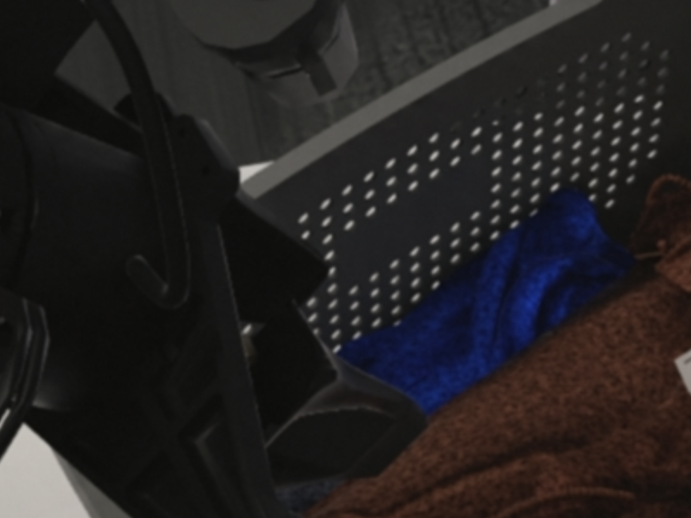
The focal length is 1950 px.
Q1. Tell me the distance from the viewpoint to the spot at [370, 57]. (Unit: centimeters)
A1. about 197.5 cm

Q2. depth check: the spot at [289, 75] vs the spot at [406, 235], which is farther
A2. the spot at [406, 235]

Q3. farther from camera: the spot at [631, 223] or the spot at [538, 430]?
A3. the spot at [631, 223]

Q4. does the spot at [645, 313] sit further than 95 cm away from the lens
A4. no

Q5. The spot at [26, 365] — depth? (Unit: centimeters)
A5. about 33.4 cm

